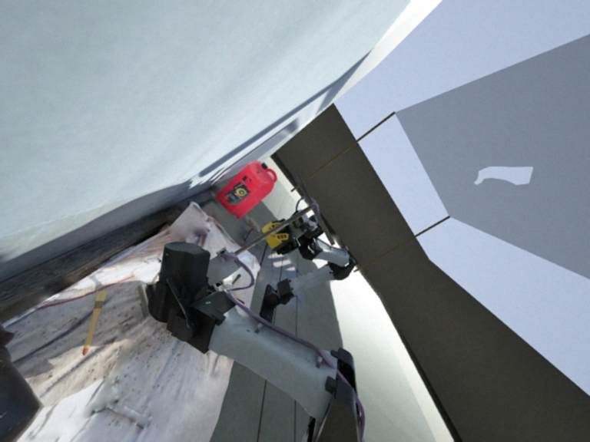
The small paint brush has a depth from the camera of 40.6 centimeters.
The width of the red plastic jerry can @ (259, 179) is 19.0 centimeters.
The span of the red plastic jerry can @ (259, 179) along its longest direction is 33.9 centimeters.
The red plastic jerry can @ (259, 179) is at a depth of 102.7 centimeters.
The distance from the red plastic jerry can @ (259, 179) to the small paint brush @ (99, 301) is 77.0 centimeters.
